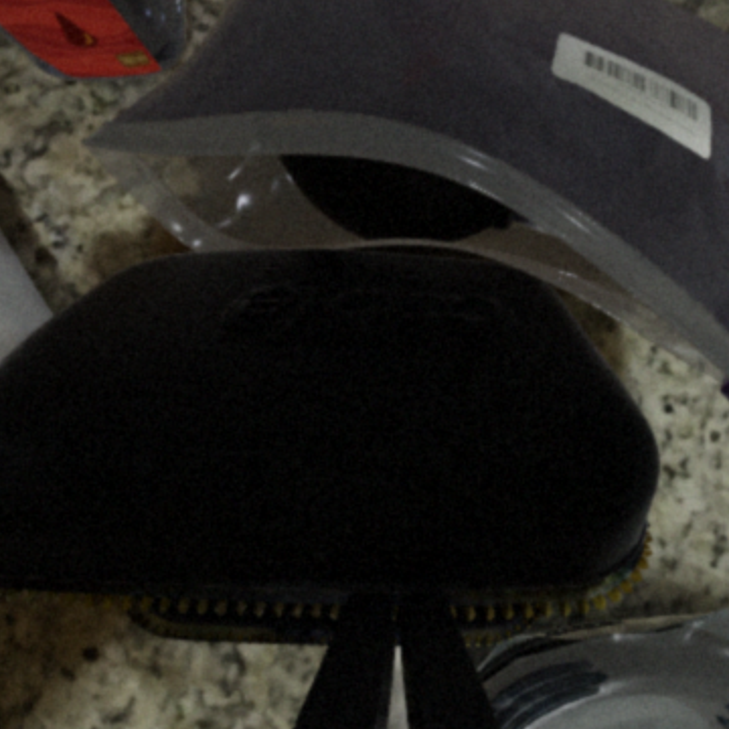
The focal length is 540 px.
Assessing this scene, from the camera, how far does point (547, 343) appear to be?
4.40 inches

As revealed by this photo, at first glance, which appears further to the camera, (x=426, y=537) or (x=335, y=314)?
(x=335, y=314)

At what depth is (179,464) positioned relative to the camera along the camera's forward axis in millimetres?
87

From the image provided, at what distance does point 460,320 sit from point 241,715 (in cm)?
17.6

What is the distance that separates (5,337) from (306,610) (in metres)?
0.133

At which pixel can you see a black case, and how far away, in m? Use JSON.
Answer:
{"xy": [335, 375], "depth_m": 0.102}

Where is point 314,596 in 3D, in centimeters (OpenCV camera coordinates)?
(-0.8, 3.8, 9.6)

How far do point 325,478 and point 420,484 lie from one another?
0.015 meters

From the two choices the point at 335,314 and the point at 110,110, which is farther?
the point at 110,110

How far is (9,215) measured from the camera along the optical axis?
0.217m

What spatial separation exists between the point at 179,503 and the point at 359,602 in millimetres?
34

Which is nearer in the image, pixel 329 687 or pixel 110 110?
pixel 329 687

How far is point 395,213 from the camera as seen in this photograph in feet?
0.509

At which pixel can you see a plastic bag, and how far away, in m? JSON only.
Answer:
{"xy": [474, 65], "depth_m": 0.119}

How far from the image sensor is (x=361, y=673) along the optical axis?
83 millimetres

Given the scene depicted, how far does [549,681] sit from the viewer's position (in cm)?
17.7

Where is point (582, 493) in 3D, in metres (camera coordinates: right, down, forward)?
(0.034, 0.020, 0.084)

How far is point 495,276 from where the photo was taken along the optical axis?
14.3 centimetres

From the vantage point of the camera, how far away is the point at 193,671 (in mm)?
211
